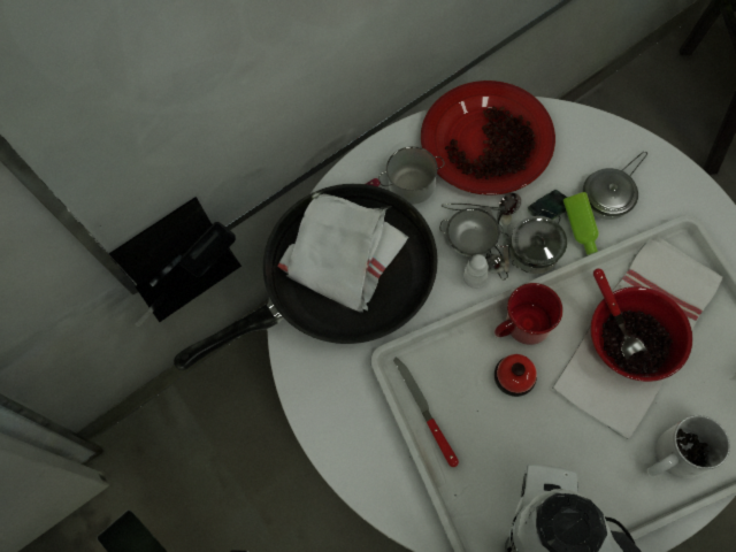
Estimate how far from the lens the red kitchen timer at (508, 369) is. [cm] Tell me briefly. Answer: 124cm from the camera.
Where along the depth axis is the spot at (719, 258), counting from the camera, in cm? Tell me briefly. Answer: Estimated at 131cm.
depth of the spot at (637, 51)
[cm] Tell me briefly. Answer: It's 236cm away.
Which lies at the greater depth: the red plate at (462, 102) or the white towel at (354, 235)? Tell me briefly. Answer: Looks like the red plate.
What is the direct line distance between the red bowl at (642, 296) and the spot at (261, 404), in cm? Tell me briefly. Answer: Around 112cm, point to point.
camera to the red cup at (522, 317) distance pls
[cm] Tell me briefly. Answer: I'd say 132cm.
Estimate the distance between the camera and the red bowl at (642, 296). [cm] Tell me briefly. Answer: 127cm from the camera.
